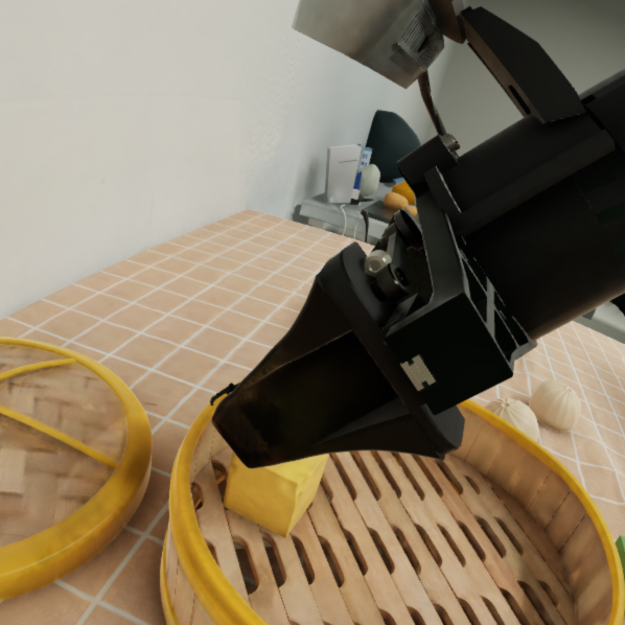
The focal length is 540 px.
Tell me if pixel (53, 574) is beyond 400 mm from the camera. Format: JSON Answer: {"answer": false}
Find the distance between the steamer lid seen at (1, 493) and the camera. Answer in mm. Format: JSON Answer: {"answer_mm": 213}
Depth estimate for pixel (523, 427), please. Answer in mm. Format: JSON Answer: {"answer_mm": 377}
